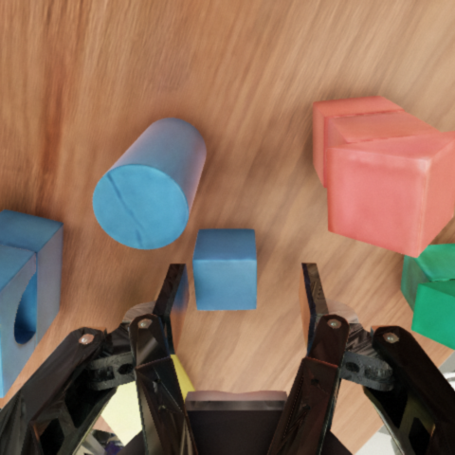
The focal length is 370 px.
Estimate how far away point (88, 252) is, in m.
0.20
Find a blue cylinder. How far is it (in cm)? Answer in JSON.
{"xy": [161, 203], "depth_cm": 11.4}
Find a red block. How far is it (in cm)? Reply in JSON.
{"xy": [389, 180], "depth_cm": 9.9}
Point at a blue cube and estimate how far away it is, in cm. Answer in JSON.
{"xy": [228, 249], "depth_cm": 17.1}
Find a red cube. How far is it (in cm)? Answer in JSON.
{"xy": [365, 125], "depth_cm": 12.1}
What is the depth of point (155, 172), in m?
0.11
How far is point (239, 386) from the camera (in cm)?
24.8
